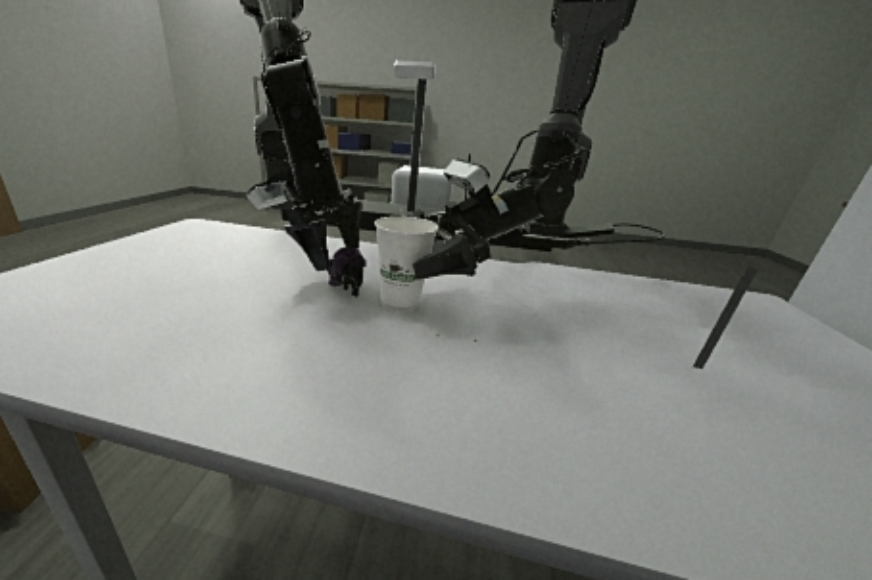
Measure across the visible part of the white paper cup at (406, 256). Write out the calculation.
Real size ≈ 13.5 cm
Edges: (406, 217), (406, 310)
Size in the image = 310 − 217 = 93 px
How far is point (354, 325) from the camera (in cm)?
46.5
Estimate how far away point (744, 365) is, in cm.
44.2
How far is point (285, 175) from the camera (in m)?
0.496
